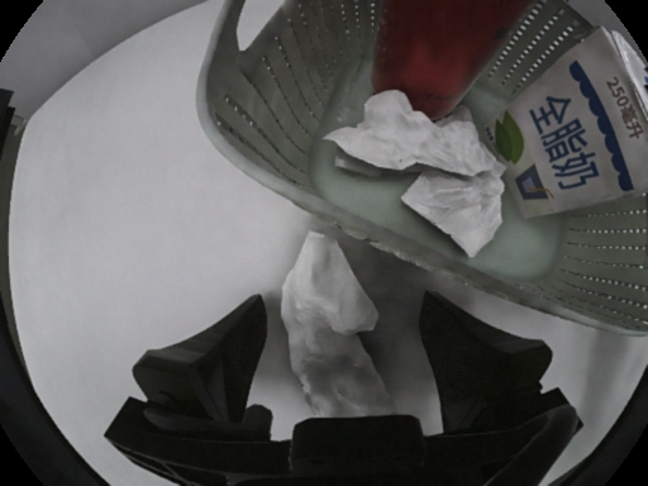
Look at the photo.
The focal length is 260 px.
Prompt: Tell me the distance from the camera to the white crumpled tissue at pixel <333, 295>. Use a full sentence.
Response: The range from the camera to the white crumpled tissue at pixel <333, 295> is 10.3 centimetres.

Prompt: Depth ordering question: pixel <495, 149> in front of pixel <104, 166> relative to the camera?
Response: yep

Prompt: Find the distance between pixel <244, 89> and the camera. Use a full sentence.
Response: Seen from the camera, pixel <244, 89> lies at a depth of 6.5 centimetres.

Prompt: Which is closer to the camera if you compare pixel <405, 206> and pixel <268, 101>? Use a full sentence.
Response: Comparing pixel <405, 206> and pixel <268, 101>, the smaller distance from the camera belongs to pixel <268, 101>.

